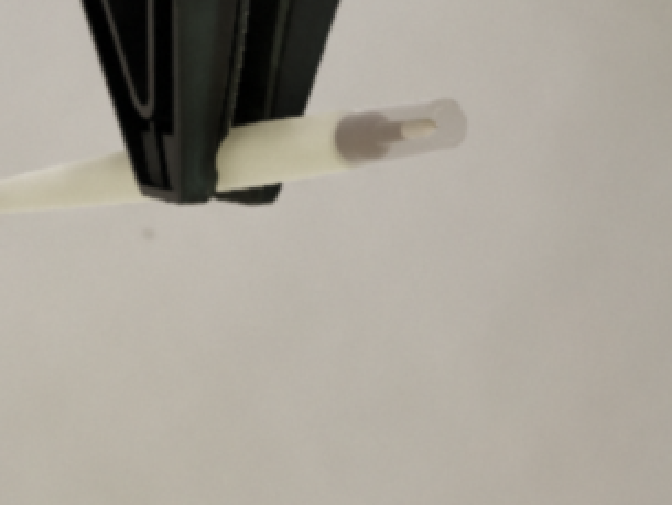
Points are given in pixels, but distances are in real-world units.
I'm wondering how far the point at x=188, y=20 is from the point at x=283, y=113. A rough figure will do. About 2 cm apart.
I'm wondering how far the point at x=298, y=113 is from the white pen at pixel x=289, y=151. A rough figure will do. About 2 cm apart.
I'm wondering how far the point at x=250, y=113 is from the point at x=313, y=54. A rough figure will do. About 1 cm apart.
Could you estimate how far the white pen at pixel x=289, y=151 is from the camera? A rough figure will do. 31 cm from the camera.
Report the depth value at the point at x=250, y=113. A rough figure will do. I'd estimate 33 cm.
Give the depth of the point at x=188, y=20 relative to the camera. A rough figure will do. Depth: 32 cm.
